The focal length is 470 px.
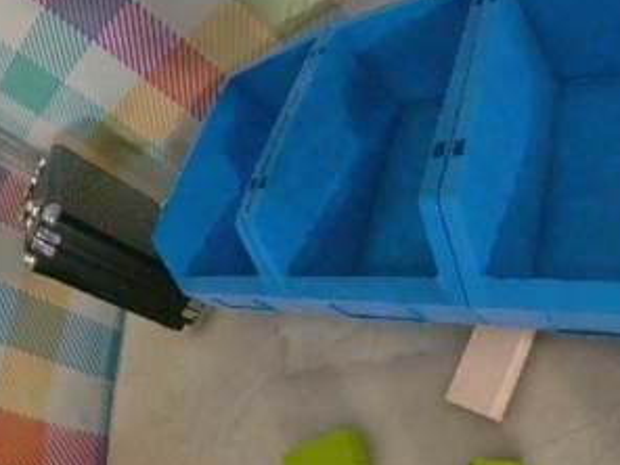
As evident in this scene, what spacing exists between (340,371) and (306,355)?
4.2 cm

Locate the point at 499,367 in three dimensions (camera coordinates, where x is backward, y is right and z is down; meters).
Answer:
(-0.245, 0.107, 0.076)

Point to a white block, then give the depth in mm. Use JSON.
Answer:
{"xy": [489, 359], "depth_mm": 252}

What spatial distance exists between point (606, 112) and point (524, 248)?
0.454 feet

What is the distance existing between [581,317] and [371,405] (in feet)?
0.561

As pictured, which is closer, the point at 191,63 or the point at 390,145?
the point at 390,145

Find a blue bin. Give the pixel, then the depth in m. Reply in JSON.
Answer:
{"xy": [566, 204], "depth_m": 0.288}

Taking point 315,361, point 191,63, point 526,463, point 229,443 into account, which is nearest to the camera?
point 526,463

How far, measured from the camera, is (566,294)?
7.77 inches

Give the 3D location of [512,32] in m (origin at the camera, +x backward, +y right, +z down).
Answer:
(-0.279, 0.126, -0.140)

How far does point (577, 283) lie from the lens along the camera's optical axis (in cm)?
19.1

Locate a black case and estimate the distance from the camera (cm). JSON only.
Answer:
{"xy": [105, 220], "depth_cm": 46.2}

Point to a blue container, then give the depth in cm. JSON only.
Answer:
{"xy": [375, 254], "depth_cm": 38.3}

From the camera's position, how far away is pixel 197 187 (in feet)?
1.530

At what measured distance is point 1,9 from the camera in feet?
1.618

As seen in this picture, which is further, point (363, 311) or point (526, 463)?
point (363, 311)

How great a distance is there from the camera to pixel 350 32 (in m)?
0.386

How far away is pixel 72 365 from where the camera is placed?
2.135 feet

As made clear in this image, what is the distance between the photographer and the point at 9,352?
58.0 centimetres

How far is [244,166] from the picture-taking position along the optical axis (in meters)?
0.506

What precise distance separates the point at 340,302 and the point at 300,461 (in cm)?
11.9
